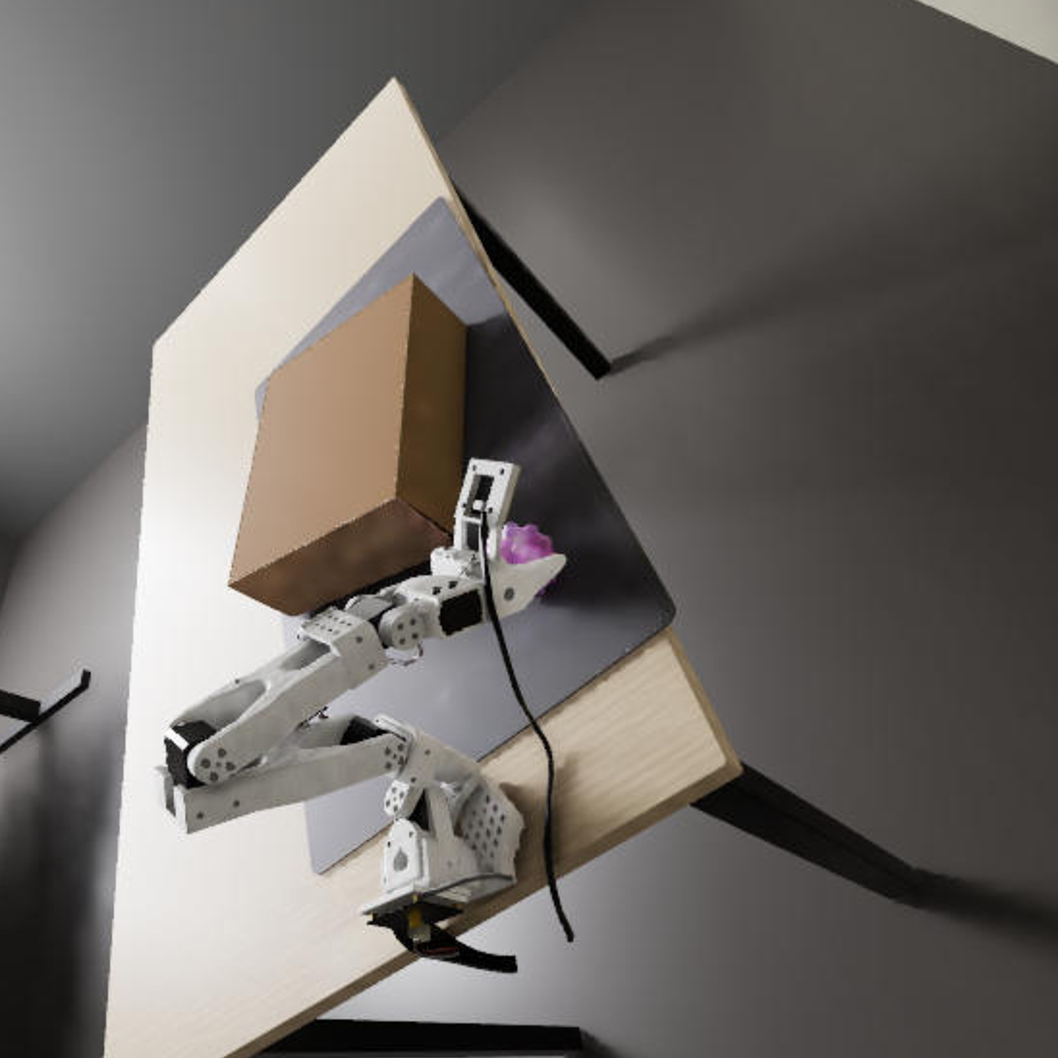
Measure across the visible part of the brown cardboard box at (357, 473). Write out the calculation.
Actual size ≈ 34.5 cm
Endpoints: (332, 600), (396, 284)
Apparent size = √((396 − 332)² + (600 − 284)²) = 322 px
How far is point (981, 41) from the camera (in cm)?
158.1
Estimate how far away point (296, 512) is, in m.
0.788
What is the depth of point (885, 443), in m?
1.360
